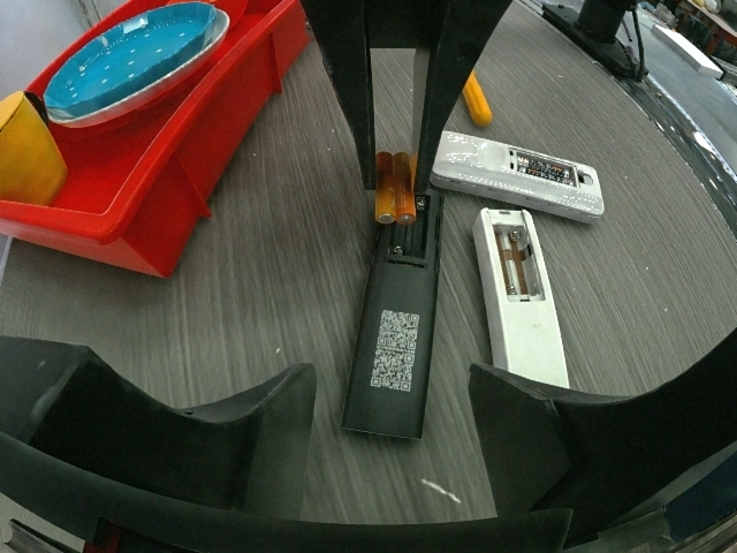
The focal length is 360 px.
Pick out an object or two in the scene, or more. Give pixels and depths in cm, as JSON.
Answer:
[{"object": "white board", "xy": [693, 57], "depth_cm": 41.4}, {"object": "white remote control", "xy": [466, 153], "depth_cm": 22.8}, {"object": "black remote control", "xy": [389, 303], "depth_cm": 18.6}]

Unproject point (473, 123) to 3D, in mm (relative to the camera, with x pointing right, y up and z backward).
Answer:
(89, 129, -276)

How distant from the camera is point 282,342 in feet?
0.627

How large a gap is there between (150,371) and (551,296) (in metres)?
0.234

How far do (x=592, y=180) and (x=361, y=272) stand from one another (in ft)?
0.591

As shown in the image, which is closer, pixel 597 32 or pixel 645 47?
pixel 597 32

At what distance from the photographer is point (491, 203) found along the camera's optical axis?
9.30 inches

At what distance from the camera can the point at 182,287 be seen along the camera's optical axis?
0.206 meters

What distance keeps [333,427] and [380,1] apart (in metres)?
0.197

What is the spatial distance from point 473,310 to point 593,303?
8.6 centimetres

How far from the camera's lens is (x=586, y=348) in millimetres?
189

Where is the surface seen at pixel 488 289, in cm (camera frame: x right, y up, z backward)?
(6.7, -0.7, -19.2)

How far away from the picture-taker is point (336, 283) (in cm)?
20.8

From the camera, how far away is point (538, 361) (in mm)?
165

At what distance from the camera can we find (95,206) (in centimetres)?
23.4

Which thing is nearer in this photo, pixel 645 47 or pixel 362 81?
pixel 362 81

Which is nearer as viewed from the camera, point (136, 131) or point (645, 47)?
point (136, 131)

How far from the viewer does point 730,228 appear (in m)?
0.236
